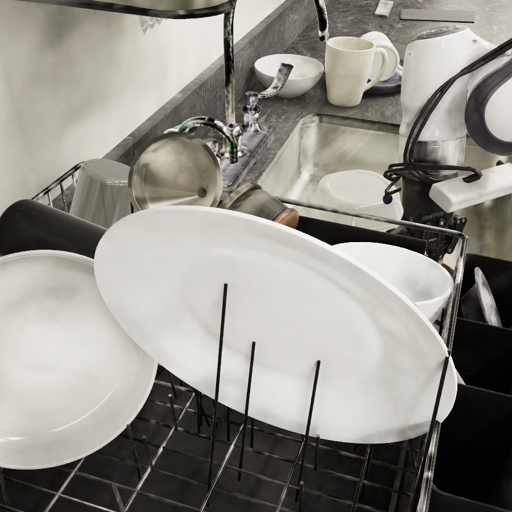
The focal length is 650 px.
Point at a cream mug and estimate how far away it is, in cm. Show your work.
Position in the image: (342, 64)
Edges: (356, 37), (356, 105)
Size in the image = 105 − 37 = 68 px
Real size ≈ 13.1 cm
Depth = focal length × real size ÷ size in the image = 650 × 13.1 ÷ 68 = 125.2 cm
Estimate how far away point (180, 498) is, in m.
0.527
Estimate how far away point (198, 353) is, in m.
0.475
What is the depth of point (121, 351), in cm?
50.4
